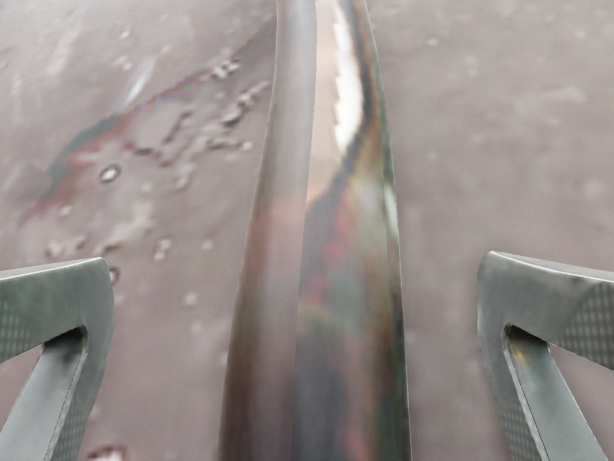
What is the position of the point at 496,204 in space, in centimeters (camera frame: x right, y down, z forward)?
(4.7, -0.7, 14.3)

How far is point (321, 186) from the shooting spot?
0.307 feet

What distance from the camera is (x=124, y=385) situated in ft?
0.44

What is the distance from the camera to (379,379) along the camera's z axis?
0.263ft

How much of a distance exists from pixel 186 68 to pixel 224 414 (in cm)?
14.3

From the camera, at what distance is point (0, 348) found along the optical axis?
63 millimetres

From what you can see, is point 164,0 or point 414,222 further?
point 164,0

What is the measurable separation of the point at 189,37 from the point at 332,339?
0.525 ft

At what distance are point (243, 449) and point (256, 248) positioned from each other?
0.03 m

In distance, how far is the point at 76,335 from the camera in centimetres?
8.7

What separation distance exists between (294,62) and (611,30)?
0.11 meters

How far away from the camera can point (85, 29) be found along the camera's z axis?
0.22 metres

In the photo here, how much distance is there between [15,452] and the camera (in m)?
0.08

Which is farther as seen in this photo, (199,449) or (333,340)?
(199,449)

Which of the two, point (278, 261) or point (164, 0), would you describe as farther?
point (164, 0)

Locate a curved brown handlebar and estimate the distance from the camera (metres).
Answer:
[315, 395], 0.076 metres

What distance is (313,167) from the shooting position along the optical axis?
96 millimetres

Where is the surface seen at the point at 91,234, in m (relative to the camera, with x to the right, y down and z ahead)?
(-0.063, 0.001, 0.163)
